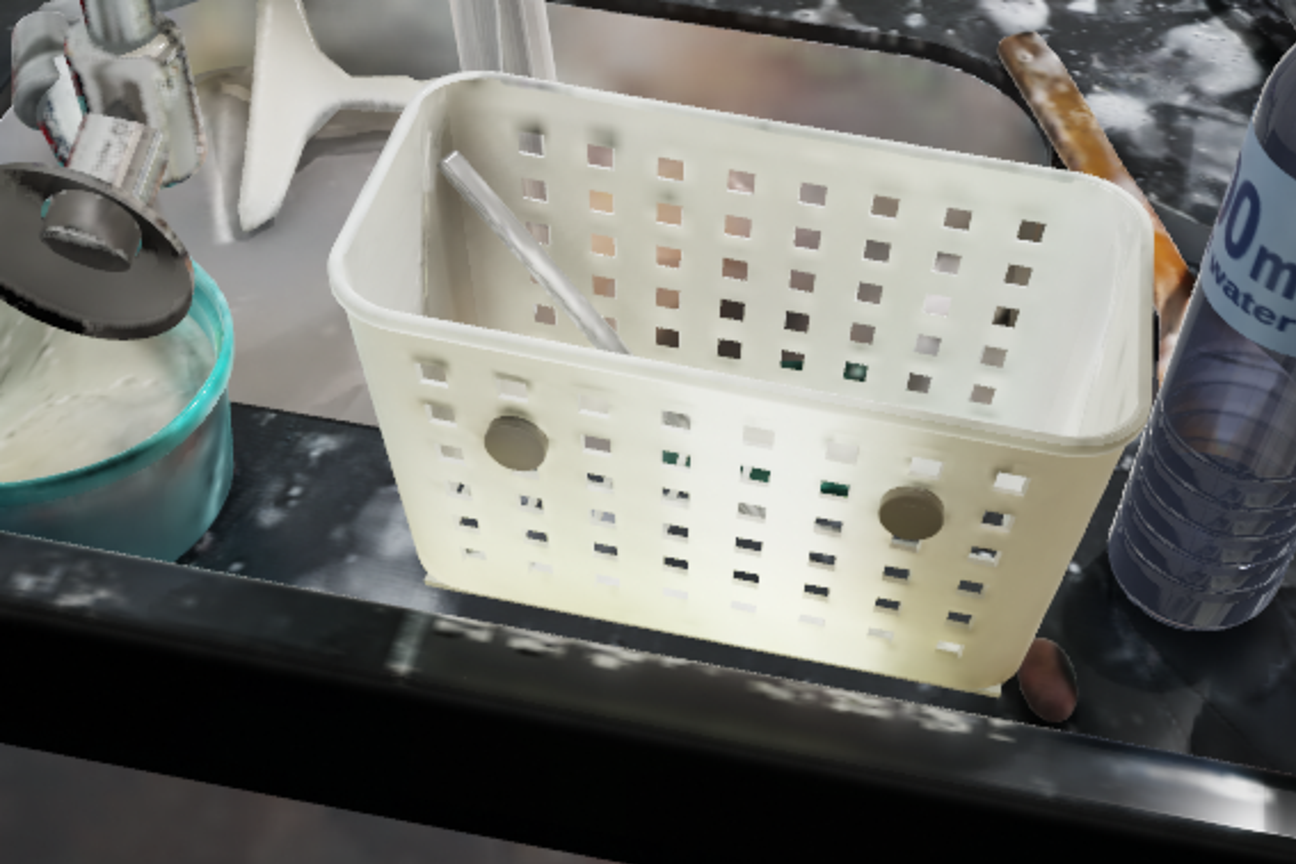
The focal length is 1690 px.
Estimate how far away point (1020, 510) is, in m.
0.35
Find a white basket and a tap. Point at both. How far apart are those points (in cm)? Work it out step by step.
White basket: at (494, 412), depth ≈ 35.7 cm
Tap: at (124, 97), depth ≈ 33.6 cm
Gap across the image ≈ 9.4 cm
Depth gap = 35.7 − 33.6 = 2.1 cm
Straight-line distance = √(gap across the image² + depth gap²) = √(9.4² + 2.1²) = 9.6 cm
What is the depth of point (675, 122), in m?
0.39
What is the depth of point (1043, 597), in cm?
37.9
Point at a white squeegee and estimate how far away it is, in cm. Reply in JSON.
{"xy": [284, 44], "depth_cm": 73.9}
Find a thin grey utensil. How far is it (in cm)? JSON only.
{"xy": [581, 318], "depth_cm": 40.4}
